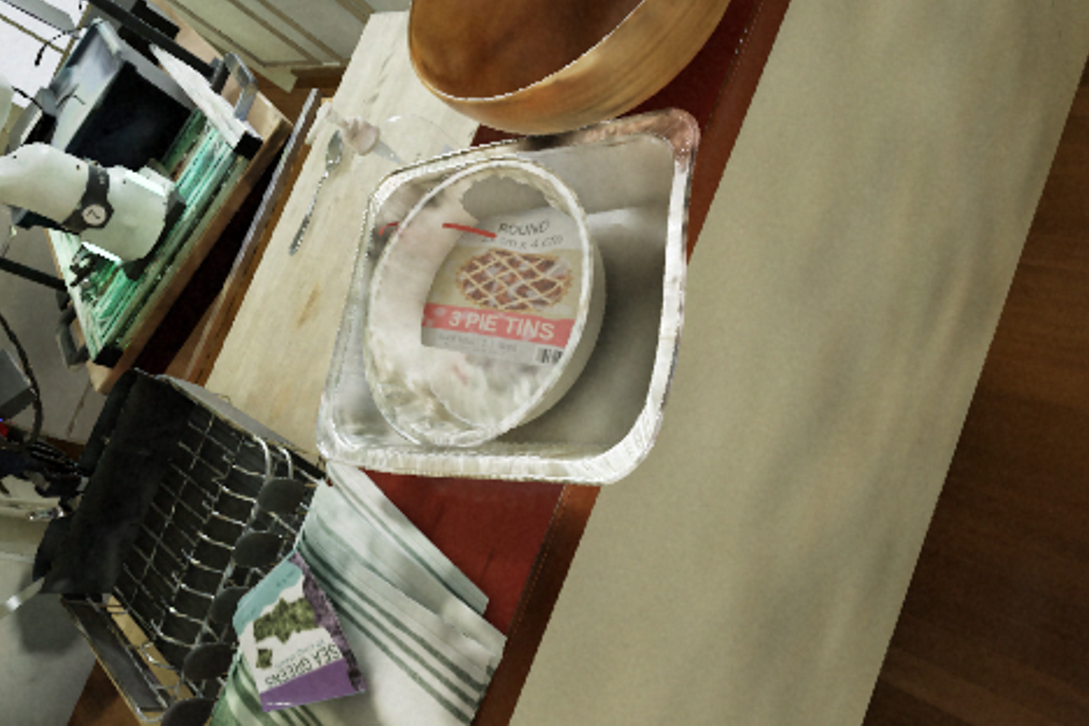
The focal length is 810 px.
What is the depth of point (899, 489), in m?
1.208
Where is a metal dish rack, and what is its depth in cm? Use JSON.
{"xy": [136, 692], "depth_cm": 91.5}
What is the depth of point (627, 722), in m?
0.789
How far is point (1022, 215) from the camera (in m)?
1.359
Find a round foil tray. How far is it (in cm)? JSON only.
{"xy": [499, 236], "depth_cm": 67.2}
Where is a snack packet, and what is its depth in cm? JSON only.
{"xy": [275, 643], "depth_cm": 63.5}
